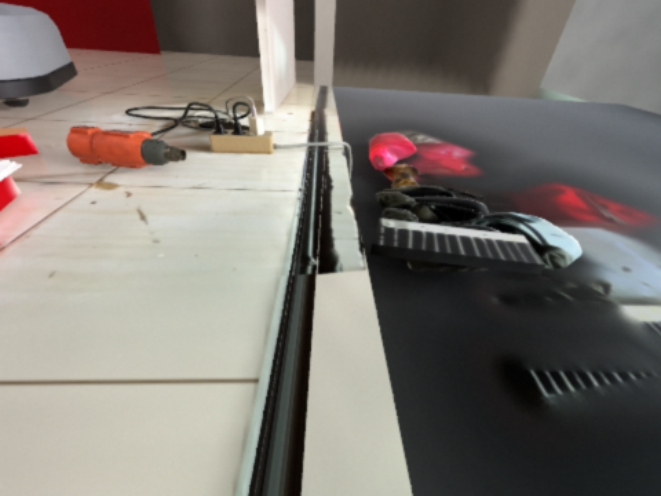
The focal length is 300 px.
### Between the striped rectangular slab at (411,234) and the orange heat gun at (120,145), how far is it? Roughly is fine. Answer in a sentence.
I get 0.61 m.

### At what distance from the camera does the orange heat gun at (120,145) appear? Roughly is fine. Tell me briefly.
Depth: 0.63 m.

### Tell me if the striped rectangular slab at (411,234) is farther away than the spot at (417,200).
No

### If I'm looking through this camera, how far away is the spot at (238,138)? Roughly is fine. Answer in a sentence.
The spot at (238,138) sits about 0.75 m away.

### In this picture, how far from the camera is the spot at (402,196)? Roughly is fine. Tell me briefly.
Close to 0.74 m.

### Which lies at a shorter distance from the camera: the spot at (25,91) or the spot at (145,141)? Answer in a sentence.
It's the spot at (145,141).

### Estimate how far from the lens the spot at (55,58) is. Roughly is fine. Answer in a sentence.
The depth is 1.08 m.

